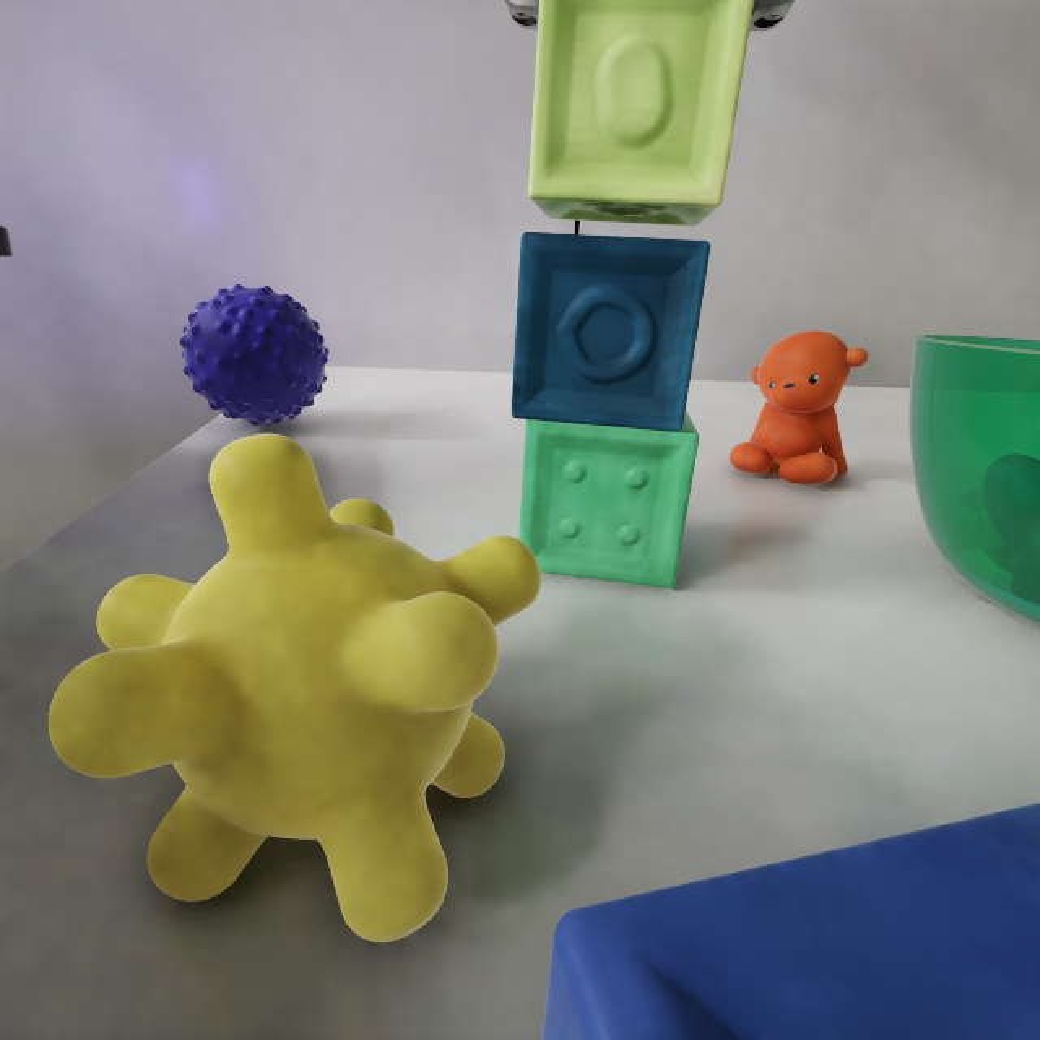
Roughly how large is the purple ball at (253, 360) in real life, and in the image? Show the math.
True size ≈ 8.2 cm
Endpoints: (250, 424), (258, 287)
Apparent size = √((258 - 250)² + (424 - 287)²) = 137 px
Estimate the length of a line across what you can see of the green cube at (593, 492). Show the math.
True size ≈ 5.4 cm
Endpoints: (521, 488), (688, 499)
Apparent size = √((688 - 521)² + (499 - 488)²) = 167 px
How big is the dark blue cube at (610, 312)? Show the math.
True size ≈ 5.4 cm
Endpoints: (604, 425), (615, 235)
Apparent size = √((615 - 604)² + (425 - 235)²) = 190 px
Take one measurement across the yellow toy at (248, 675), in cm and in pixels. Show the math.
True size ≈ 7.3 cm
Endpoints: (99, 609), (493, 784)
Apparent size = √((493 - 99)² + (784 - 609)²) = 431 px
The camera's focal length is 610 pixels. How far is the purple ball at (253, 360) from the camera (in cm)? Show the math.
Distance from the camera = focal length · true size / apparent size = 610 · 8.2 / 137 = 36.5 cm
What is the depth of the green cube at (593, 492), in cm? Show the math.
Distance from the camera = focal length · true size / apparent size = 610 · 5.4 / 167 = 19.7 cm
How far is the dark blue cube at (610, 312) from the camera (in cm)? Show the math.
Distance from the camera = focal length · true size / apparent size = 610 · 5.4 / 190 = 17.3 cm
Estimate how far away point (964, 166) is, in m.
0.721
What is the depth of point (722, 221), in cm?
69.9
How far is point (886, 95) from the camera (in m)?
0.678
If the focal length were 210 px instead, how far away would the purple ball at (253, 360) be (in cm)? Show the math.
Distance from the camera = focal length · true size / apparent size = 210 · 8.2 / 137 = 12.6 cm
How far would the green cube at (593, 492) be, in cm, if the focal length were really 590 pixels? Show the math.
Distance from the camera = focal length · true size / apparent size = 590 · 5.4 / 167 = 19.1 cm
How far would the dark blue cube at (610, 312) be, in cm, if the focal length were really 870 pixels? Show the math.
Distance from the camera = focal length · true size / apparent size = 870 · 5.4 / 190 = 24.7 cm
